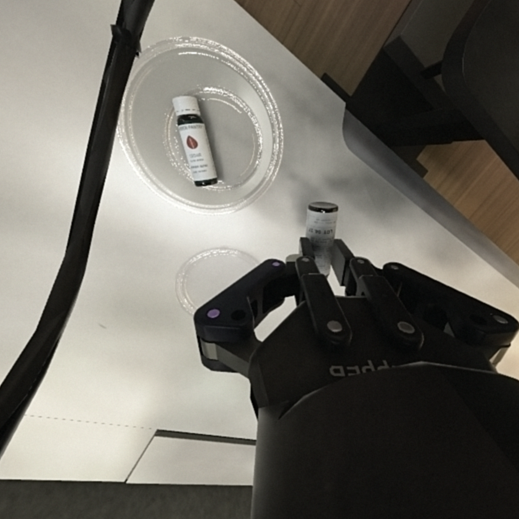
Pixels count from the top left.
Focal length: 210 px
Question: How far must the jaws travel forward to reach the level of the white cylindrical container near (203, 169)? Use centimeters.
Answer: 6.1 cm

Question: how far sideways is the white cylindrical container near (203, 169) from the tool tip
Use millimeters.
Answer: left by 109 mm

